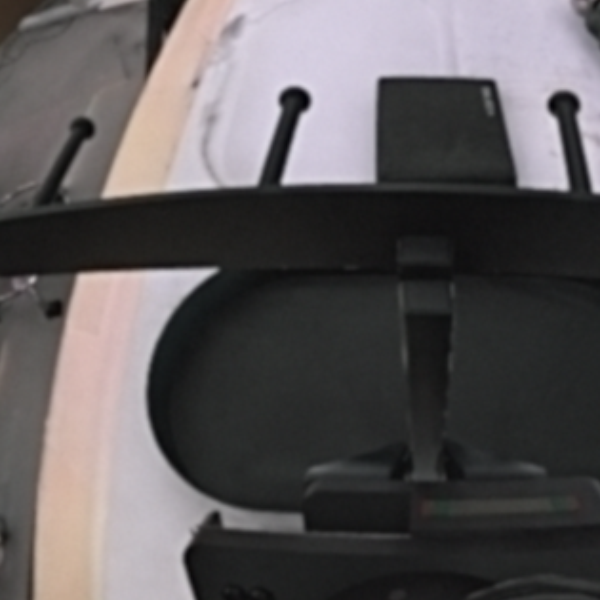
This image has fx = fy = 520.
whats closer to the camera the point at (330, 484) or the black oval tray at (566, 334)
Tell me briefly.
The point at (330, 484) sits closer.
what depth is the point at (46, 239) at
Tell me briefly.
It's roughly 11.3cm from the lens.
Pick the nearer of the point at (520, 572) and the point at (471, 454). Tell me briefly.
The point at (520, 572) is closer to the camera.
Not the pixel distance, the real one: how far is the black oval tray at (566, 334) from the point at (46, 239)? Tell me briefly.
Approximately 26.3cm.
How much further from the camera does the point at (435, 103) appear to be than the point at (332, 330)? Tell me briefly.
Roughly 6.1cm.
